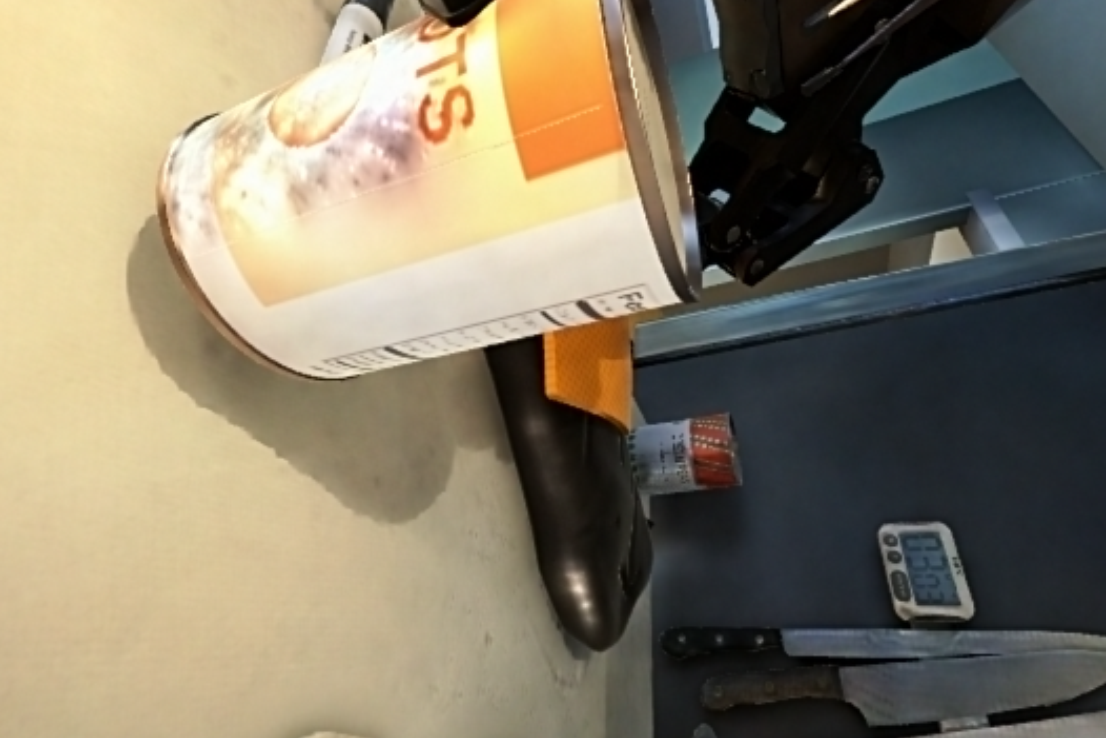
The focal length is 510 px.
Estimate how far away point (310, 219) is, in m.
0.103
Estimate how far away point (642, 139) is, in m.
0.082
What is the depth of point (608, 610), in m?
0.318
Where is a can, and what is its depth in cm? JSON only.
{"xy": [314, 274], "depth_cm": 10.8}
